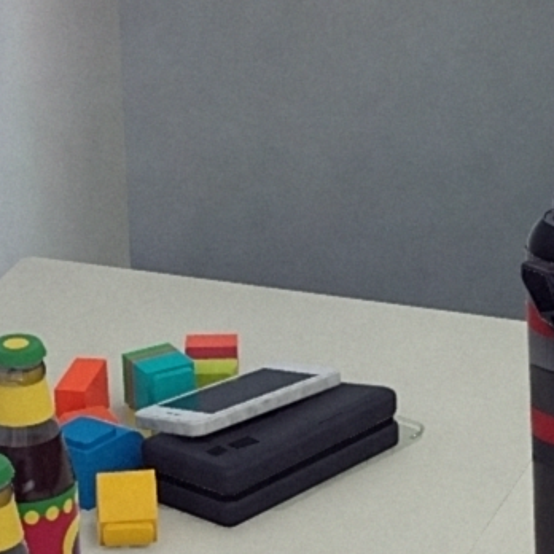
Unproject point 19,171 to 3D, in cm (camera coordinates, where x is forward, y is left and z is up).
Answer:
(216.6, 17.4, 7.2)

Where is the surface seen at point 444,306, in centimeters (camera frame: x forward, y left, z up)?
(216.9, -11.5, -2.0)

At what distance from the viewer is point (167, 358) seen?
6.158 feet

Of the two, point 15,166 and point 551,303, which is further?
point 15,166

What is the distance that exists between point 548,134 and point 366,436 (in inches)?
14.37

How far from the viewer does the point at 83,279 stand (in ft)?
6.931

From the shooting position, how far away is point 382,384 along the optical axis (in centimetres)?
194.3

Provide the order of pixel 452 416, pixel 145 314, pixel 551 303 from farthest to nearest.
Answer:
pixel 145 314, pixel 452 416, pixel 551 303

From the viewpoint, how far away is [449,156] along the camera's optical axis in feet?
6.984

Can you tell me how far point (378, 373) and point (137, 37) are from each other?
298 mm

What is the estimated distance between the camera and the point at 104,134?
90.53 inches

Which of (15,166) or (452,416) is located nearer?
(452,416)

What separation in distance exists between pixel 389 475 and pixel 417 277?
35.6 centimetres

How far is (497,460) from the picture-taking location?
6.032 feet

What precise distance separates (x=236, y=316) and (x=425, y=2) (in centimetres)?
24.3

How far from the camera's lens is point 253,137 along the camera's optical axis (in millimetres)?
2121

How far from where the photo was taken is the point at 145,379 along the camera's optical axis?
1.862 meters
